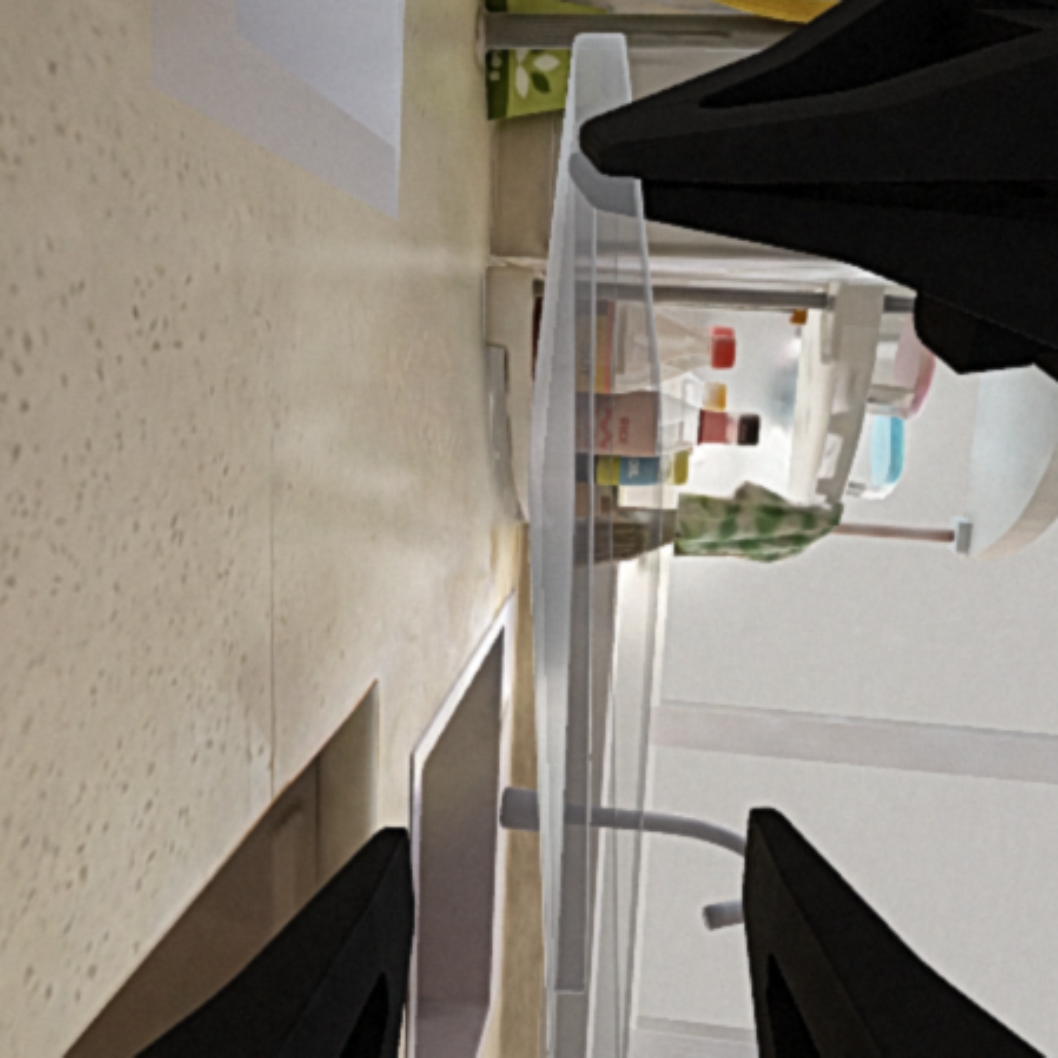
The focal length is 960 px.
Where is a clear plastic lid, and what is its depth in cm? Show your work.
Pixel: (597, 394)
Edges: (530, 545), (659, 545)
Span in pixels = 659 − 530 = 129 px
Actual span ≈ 1.0 cm
Distance from the camera = focal length × actual span / span in pixels = 960 × 1.0 / 129 = 7.4 cm
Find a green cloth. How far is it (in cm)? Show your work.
Pixel: (750, 512)
Edges: (676, 515), (833, 528)
Span in pixels = √((833 − 676)² + (528 − 515)²) = 158 px
Actual span ≈ 15.5 cm
Distance from the camera = focal length × actual span / span in pixels = 960 × 15.5 / 158 = 94.2 cm
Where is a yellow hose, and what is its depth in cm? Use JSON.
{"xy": [807, 8], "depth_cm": 69.5}
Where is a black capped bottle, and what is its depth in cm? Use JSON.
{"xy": [684, 425], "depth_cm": 91.1}
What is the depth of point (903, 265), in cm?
12.1
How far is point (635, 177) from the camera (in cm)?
11.7
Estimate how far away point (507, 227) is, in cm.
85.2
